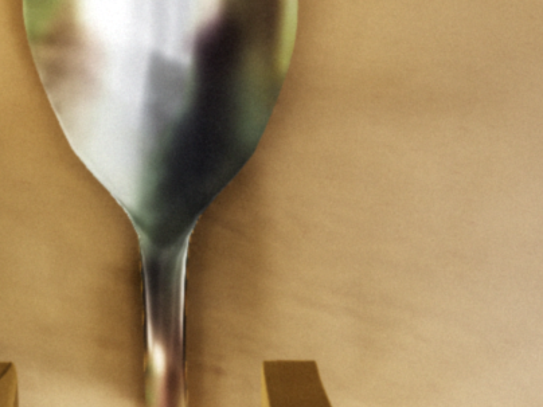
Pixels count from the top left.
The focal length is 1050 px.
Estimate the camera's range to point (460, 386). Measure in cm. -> around 15.5 cm
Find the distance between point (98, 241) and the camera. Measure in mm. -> around 151 mm
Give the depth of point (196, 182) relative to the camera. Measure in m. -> around 0.143 m
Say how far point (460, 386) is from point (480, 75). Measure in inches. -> around 1.8 in
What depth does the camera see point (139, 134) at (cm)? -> around 14.5 cm
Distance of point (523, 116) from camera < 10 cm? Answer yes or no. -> no
